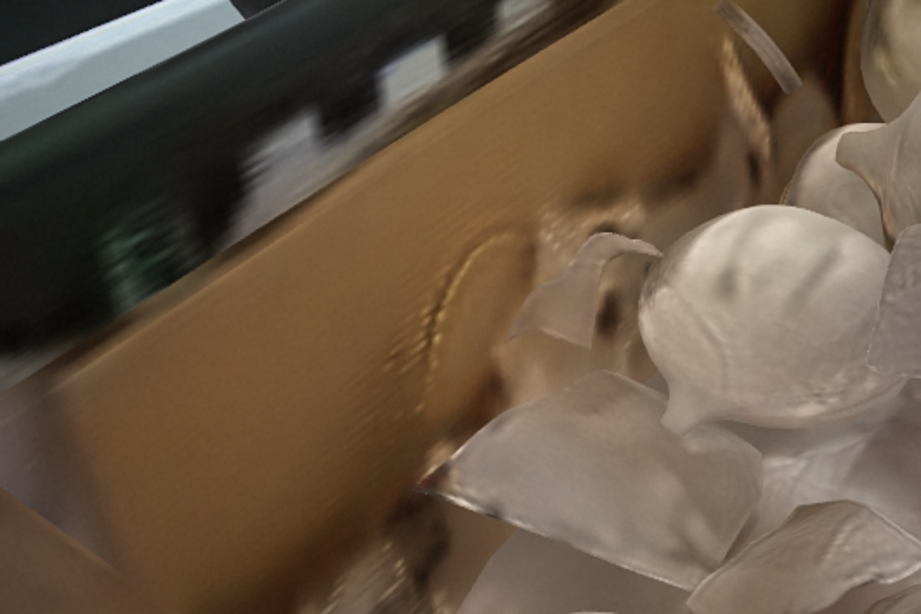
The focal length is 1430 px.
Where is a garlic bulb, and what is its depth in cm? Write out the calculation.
Position in the image: (750, 285)
Opposite edges: (752, 206), (784, 428)
Size in the image = sqrt((784 - 752)**2 + (428 - 206)**2) = 224 px
True size ~ 3.7 cm
Depth = focal length * true size / size in the image = 1430 * 3.7 / 224 = 23.6 cm
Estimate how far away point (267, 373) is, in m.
0.181
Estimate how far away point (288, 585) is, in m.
0.196
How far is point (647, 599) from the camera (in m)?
0.222
